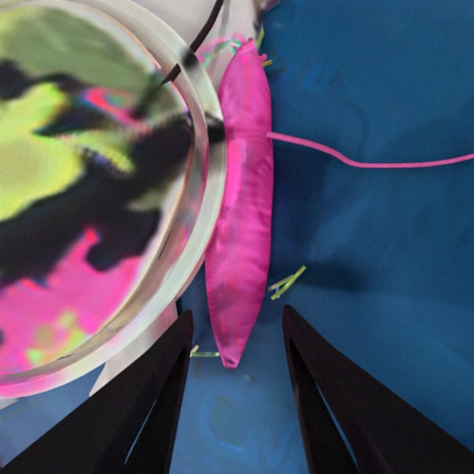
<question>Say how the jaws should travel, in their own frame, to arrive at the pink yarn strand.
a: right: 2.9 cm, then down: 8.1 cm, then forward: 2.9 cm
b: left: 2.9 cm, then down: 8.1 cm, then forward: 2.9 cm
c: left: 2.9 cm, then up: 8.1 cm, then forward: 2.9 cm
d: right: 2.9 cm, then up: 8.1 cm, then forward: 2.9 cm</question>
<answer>d: right: 2.9 cm, then up: 8.1 cm, then forward: 2.9 cm</answer>
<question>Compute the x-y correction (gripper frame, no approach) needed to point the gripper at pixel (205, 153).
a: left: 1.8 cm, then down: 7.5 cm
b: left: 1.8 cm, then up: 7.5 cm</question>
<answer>b: left: 1.8 cm, then up: 7.5 cm</answer>
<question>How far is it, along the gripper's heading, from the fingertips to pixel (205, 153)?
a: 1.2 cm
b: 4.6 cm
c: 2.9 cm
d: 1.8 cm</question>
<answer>b: 4.6 cm</answer>
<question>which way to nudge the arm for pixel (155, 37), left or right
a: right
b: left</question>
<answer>b: left</answer>
